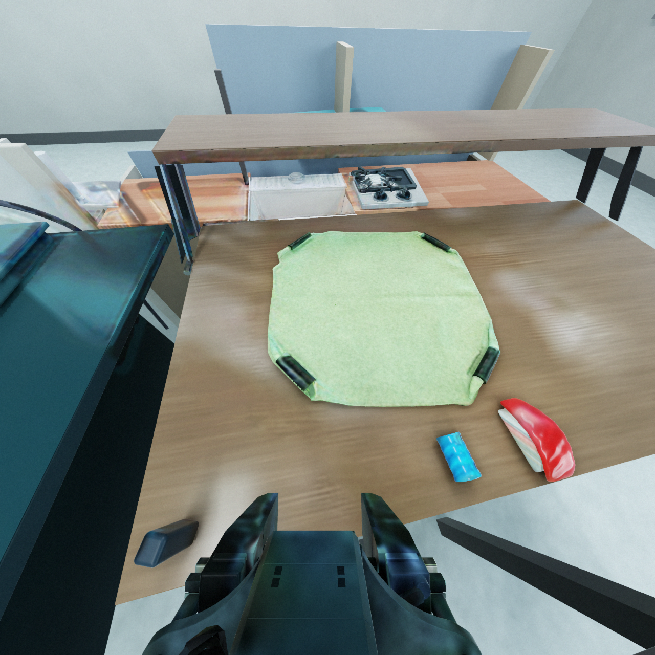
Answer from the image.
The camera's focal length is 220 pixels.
Question: Distance between the cord at (x=69, y=226) and point (x=215, y=211) please
[centimeters]
Answer: 31.8 cm

Question: how far away is point (x=232, y=450) from the camera in this shot
[centimeters]
Answer: 20.5 cm

Question: What's the range from the camera to the cord at (x=69, y=226) in centimeters?
Answer: 36.6 cm

Question: Depth to the blue cylinder at (x=457, y=453), please. [centimeters]
Answer: 18.9 cm

